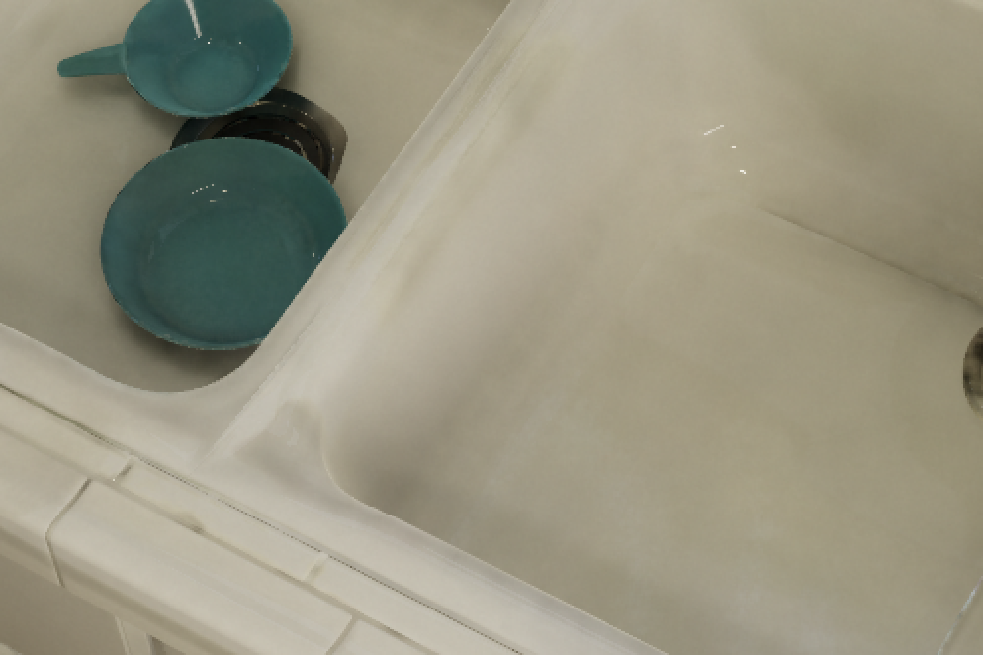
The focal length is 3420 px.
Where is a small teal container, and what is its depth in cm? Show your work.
Position in the image: (169, 50)
Opposite edges: (99, 48), (292, 48)
Size in the image = 292 - 99 = 193 px
True size ~ 11.6 cm
Depth = focal length * true size / size in the image = 3420 * 11.6 / 193 = 205.6 cm
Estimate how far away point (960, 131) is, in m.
1.88
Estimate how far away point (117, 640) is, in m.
1.76
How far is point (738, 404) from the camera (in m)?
1.89
